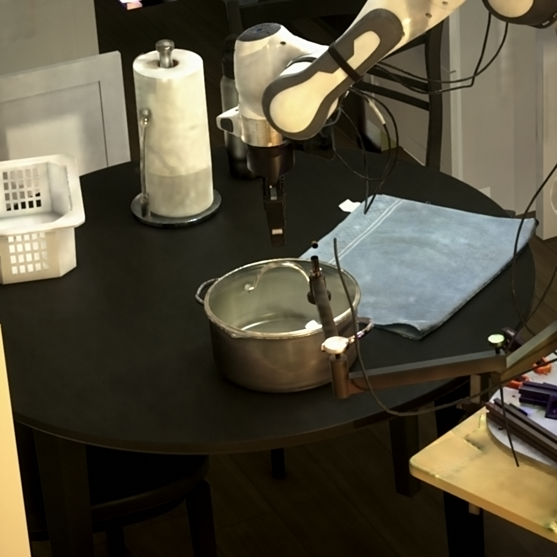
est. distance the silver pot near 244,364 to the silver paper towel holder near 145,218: 0.63m
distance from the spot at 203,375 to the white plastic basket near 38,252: 0.46m
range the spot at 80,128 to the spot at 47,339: 1.41m
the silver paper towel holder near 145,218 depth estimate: 3.96m
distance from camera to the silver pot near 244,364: 3.41m
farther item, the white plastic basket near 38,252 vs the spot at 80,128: the spot at 80,128
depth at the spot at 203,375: 3.49m
